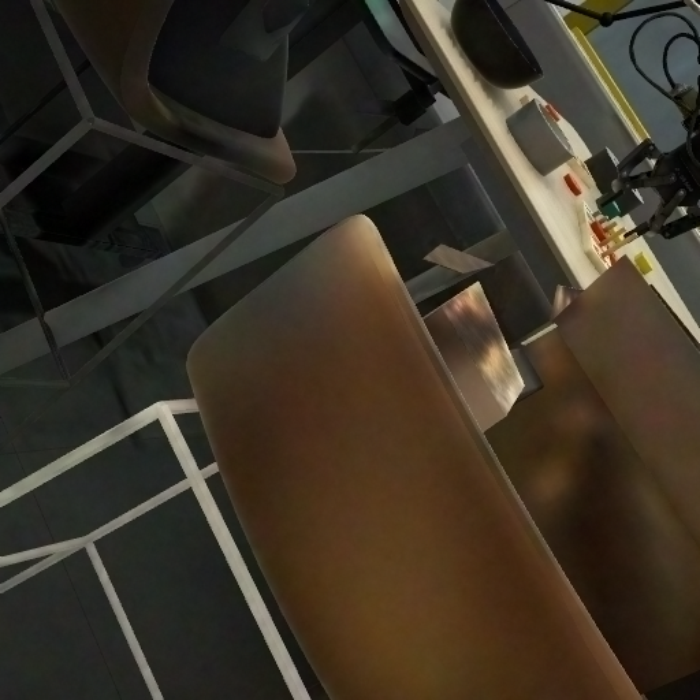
From the look of it, the surface at (x=465, y=265) is 88.0 cm from the camera.
In this photo, of the chair at pixel (x=137, y=23) and the black bowl at pixel (x=476, y=23), the more distant one is the black bowl.
The z-distance from the camera to the grey tape roll at pixel (x=544, y=155) is 136.6 cm.
